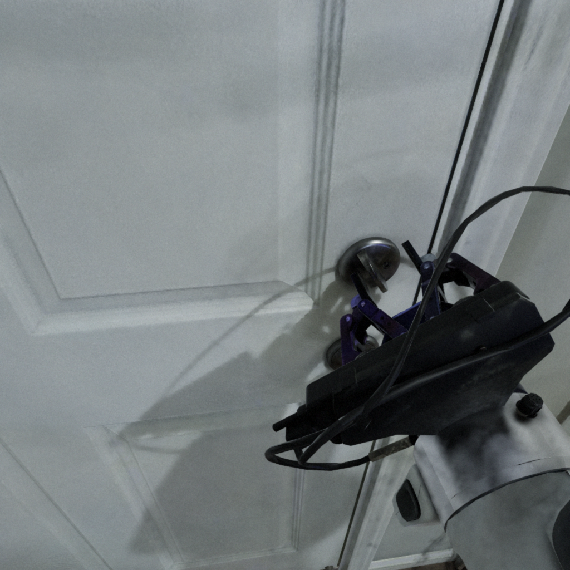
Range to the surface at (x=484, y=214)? about 38.6 cm
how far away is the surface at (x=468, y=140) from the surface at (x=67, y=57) about 30.8 cm
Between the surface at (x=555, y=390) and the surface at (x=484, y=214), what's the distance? about 41.1 cm
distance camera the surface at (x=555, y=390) about 63.9 cm
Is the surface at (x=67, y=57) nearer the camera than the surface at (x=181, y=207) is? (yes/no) yes
